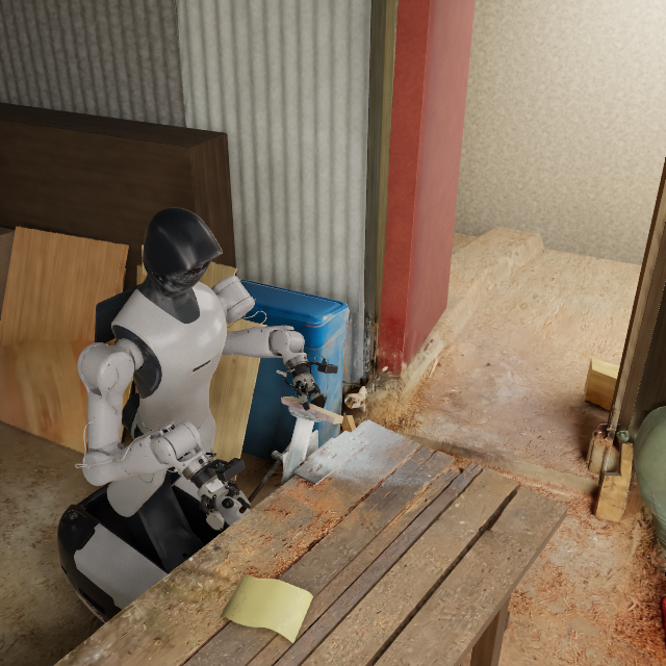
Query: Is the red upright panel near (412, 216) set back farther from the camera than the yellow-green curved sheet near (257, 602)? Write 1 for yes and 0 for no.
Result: 1
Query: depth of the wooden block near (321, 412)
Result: The camera is 2.35 m from the wooden block near (321, 412).
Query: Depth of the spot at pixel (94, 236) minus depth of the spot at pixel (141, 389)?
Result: Estimated 1.39 m.
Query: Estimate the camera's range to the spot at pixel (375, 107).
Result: I'd estimate 3.03 m.
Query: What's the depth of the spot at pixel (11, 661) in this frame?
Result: The camera is 2.58 m from the spot at pixel (11, 661).
